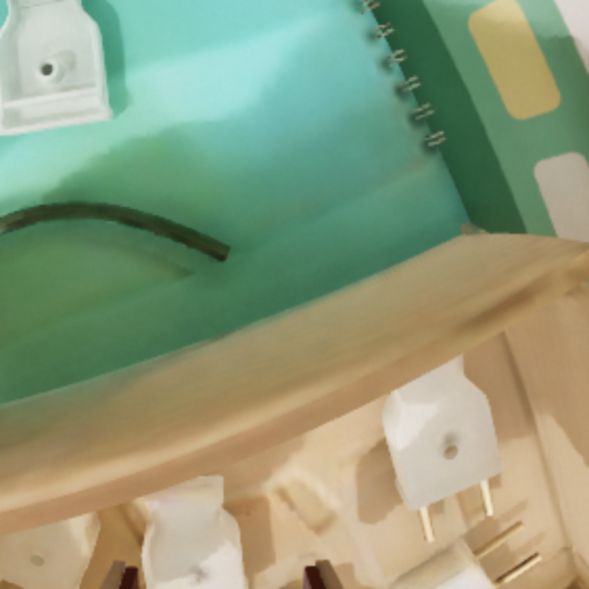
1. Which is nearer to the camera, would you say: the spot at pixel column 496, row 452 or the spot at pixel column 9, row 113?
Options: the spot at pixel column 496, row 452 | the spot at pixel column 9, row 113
the spot at pixel column 9, row 113
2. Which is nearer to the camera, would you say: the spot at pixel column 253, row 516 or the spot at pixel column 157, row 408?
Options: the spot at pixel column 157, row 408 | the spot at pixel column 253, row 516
the spot at pixel column 157, row 408
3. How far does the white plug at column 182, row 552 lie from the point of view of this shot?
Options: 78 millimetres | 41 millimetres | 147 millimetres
147 millimetres
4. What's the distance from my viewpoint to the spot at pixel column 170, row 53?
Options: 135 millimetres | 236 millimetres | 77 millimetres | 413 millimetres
135 millimetres
